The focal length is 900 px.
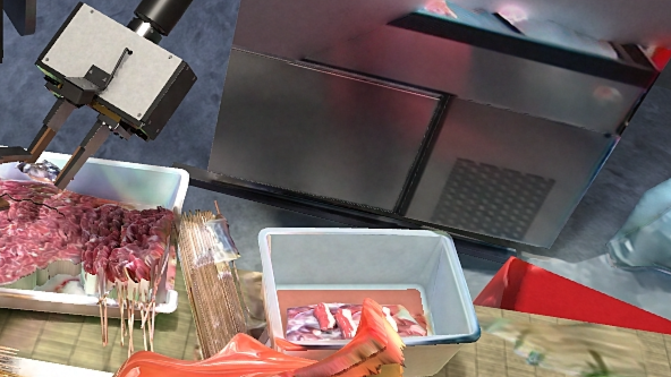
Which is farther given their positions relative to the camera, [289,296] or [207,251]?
[207,251]

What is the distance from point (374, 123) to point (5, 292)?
115.7cm

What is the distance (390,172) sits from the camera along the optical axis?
7.302 ft

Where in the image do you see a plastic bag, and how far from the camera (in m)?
(617, 258), 2.540 m

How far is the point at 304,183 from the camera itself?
228.0 centimetres

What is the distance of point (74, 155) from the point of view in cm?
92.9

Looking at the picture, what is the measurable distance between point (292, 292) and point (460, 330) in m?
0.223

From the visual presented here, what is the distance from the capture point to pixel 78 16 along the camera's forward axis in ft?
3.131

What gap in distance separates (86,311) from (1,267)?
0.121m

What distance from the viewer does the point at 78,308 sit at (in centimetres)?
116.2

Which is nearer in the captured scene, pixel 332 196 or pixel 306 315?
pixel 306 315

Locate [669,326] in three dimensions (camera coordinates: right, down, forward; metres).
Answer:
(0.666, 0.276, 1.795)

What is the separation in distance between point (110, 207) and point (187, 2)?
44.2cm

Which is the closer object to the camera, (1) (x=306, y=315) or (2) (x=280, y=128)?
(1) (x=306, y=315)

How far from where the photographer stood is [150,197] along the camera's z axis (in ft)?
4.383

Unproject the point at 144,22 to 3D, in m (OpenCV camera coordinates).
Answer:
(-0.202, -0.176, 0.956)

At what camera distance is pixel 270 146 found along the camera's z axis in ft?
7.204

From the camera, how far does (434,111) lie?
207.2cm
